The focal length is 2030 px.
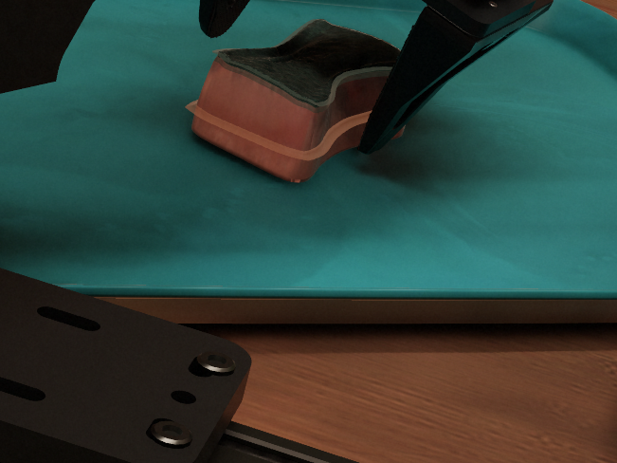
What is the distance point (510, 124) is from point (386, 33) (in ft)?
0.304

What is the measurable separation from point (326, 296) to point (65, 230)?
3.46 inches

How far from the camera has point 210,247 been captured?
0.626 m

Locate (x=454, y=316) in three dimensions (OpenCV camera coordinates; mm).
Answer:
(44, 26, 615)

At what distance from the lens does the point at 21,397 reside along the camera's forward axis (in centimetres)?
45.6

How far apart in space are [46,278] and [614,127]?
1.048 ft

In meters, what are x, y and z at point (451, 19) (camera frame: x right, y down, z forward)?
(0.045, -0.067, 0.642)

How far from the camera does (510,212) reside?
711 mm

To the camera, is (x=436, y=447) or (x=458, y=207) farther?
(x=458, y=207)

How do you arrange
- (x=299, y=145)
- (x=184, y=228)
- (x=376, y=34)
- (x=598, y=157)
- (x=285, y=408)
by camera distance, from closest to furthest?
(x=285, y=408)
(x=184, y=228)
(x=299, y=145)
(x=598, y=157)
(x=376, y=34)

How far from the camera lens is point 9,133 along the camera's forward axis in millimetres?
669

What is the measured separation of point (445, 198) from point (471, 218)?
0.015 meters

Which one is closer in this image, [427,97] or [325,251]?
[325,251]

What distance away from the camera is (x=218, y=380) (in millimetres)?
477

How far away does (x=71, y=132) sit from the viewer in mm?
683

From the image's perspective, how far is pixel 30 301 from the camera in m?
0.492

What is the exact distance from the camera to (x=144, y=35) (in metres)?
0.789

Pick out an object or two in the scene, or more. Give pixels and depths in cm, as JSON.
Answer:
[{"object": "sponge", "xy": [284, 126], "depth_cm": 68.3}]
